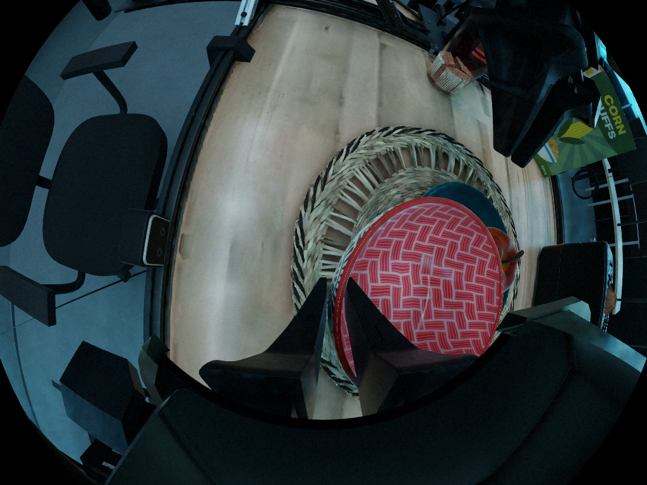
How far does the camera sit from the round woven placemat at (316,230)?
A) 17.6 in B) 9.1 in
B
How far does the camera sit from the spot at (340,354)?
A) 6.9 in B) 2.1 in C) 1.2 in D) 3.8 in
D
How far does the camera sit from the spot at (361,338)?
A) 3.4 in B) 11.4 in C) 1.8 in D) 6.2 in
A
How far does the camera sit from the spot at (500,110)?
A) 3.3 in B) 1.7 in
A
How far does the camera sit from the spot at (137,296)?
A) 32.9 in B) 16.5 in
A
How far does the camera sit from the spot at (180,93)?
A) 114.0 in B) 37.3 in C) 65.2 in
B
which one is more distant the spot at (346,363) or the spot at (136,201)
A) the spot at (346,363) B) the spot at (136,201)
B
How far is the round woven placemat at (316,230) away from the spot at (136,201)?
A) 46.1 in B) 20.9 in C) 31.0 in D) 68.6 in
B
